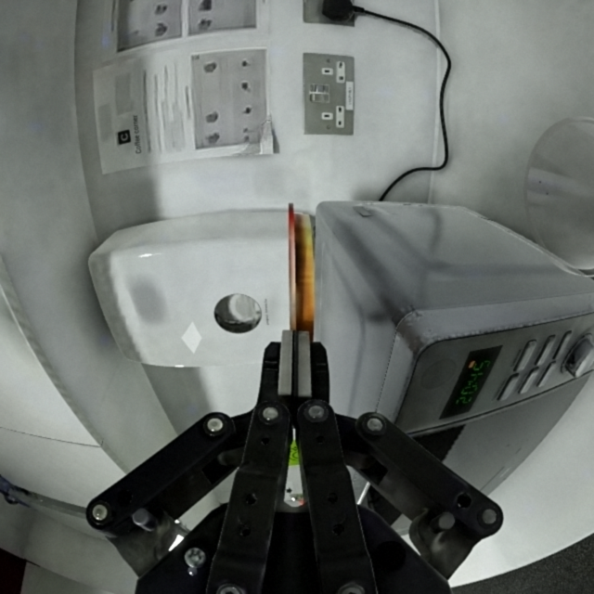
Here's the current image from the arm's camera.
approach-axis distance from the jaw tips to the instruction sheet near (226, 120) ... 0.407 metres
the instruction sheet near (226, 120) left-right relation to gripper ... left
